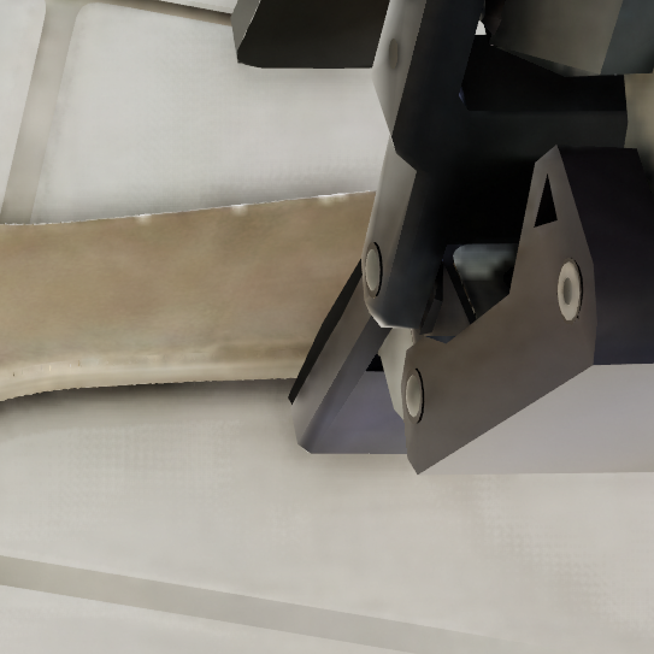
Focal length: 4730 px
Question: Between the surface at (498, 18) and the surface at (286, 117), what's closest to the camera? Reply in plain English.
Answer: Checking the surface at (498, 18) against the surface at (286, 117), the one with less depth is the surface at (498, 18).

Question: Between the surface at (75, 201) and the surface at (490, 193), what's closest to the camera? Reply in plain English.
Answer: Checking the surface at (75, 201) against the surface at (490, 193), the one with less depth is the surface at (490, 193).

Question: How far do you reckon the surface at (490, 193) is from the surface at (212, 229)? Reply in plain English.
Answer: Measured in 3D, the distance from the surface at (490, 193) to the surface at (212, 229) is 8.4 centimetres.

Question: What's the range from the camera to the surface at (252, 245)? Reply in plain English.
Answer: The camera is separated from the surface at (252, 245) by 55.9 centimetres.

